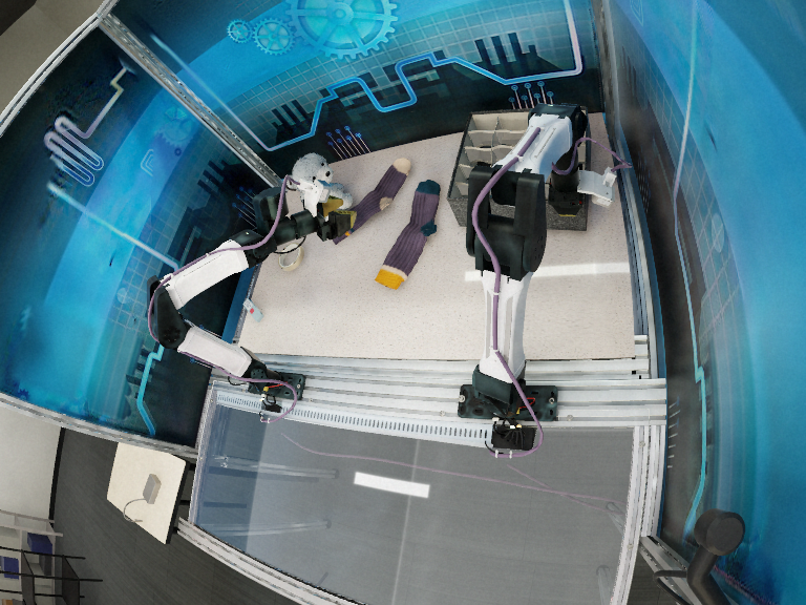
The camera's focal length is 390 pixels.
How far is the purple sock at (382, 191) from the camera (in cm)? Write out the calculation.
Actual size ≈ 33.1 cm
Edges: (334, 243), (411, 162)
Size in pixels = √((411 − 334)² + (243 − 162)²) = 112 px
Depth = focal length × actual size / size in pixels = 390 × 33.1 / 112 = 115.3 cm
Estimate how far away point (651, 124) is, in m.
0.549
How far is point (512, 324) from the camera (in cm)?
52.5
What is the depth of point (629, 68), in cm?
60.4
